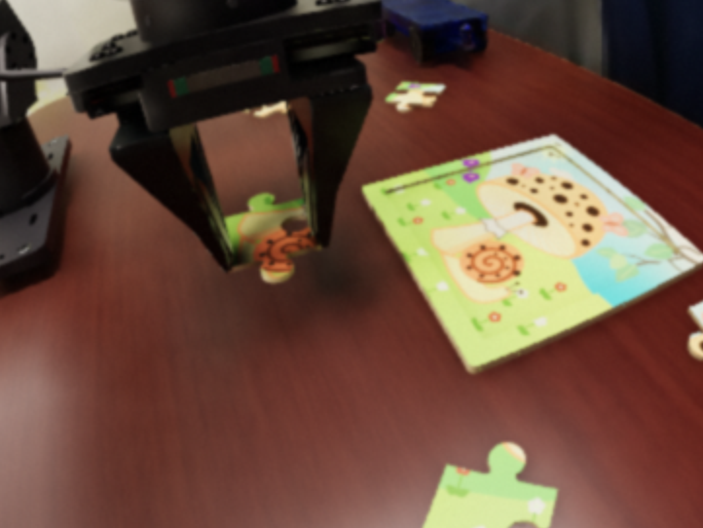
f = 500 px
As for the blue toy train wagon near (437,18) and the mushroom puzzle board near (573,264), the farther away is the blue toy train wagon.
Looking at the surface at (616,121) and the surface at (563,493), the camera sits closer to the surface at (563,493).
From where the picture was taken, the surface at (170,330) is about 23 cm away.
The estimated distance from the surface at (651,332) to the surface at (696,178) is 15 cm.
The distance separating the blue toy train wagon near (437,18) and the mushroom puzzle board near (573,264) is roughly 32 cm.
